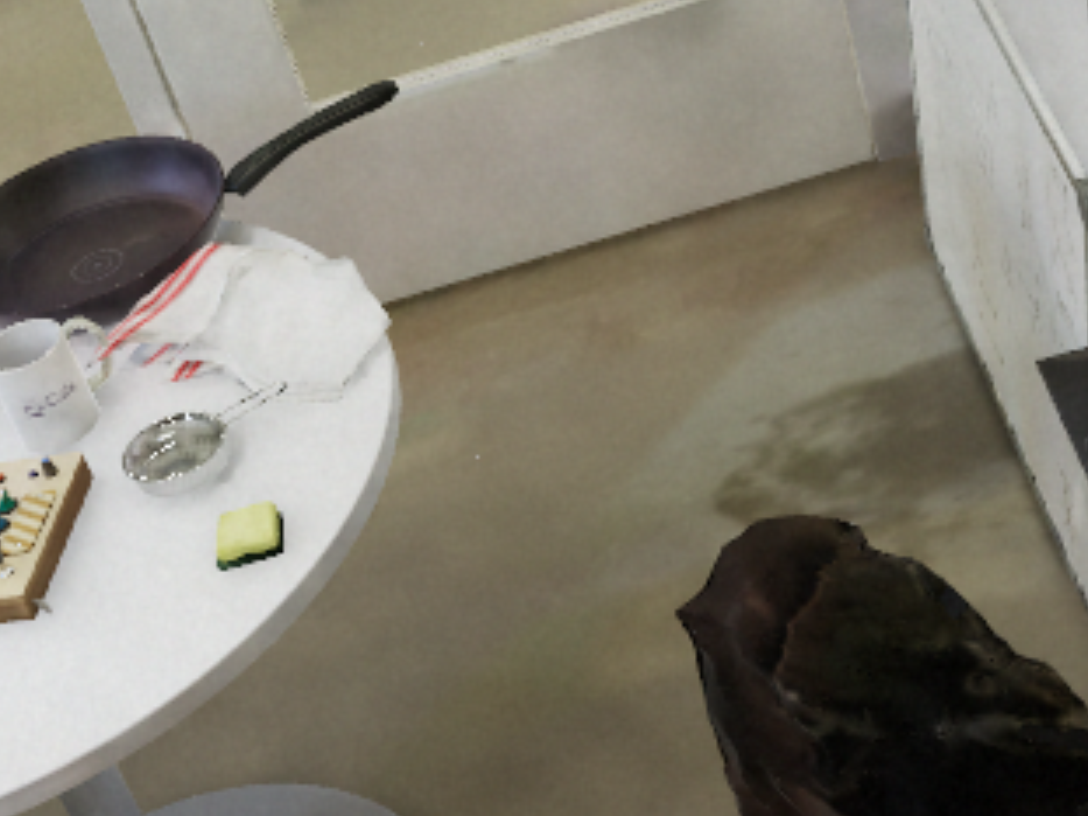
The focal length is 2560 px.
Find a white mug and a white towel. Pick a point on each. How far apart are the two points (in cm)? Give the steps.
White mug: at (47, 415), depth ≈ 237.6 cm
White towel: at (271, 320), depth ≈ 243.2 cm
Offset across the image ≈ 22.3 cm
Depth offset = 243.2 - 237.6 = 5.6 cm
Straight-line distance = sqrt(offset across the image^2 + depth offset^2) = sqrt(22.3^2 + 5.6^2) = 23.0 cm
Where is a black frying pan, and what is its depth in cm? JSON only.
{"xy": [120, 229], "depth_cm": 267.5}
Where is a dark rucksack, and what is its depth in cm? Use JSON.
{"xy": [942, 709], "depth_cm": 254.2}
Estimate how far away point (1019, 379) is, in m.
3.077
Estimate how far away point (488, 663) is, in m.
3.154
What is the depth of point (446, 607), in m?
3.257
